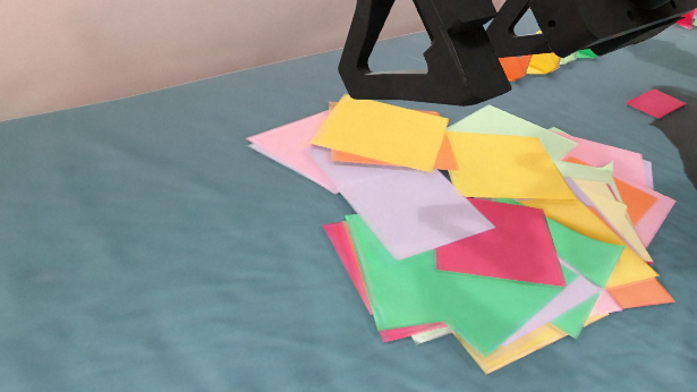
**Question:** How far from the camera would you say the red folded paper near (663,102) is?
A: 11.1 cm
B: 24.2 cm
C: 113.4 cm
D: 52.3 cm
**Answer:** D

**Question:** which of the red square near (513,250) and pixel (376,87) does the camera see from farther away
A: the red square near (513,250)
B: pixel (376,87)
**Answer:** A

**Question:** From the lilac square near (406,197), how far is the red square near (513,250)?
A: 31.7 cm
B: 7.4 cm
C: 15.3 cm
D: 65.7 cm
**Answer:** B

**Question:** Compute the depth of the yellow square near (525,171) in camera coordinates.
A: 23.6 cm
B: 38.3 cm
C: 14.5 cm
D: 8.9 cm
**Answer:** B

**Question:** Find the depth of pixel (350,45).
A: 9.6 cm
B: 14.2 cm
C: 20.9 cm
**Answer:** C

